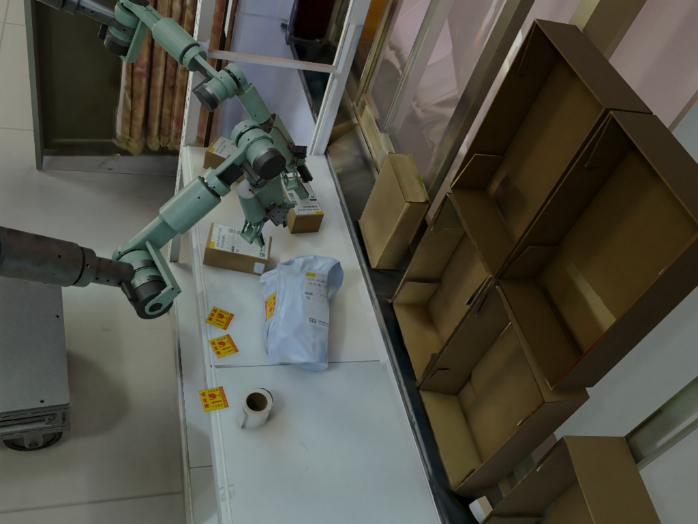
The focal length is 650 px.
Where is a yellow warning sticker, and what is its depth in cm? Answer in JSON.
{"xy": [221, 317], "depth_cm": 141.7}
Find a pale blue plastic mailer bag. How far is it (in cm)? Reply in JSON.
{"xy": [305, 280], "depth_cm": 138.4}
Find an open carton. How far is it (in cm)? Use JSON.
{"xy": [629, 217], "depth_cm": 96.2}
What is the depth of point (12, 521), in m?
1.710
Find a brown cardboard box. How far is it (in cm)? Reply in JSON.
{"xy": [396, 201], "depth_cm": 149.3}
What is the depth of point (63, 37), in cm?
231.3
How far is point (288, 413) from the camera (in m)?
1.308
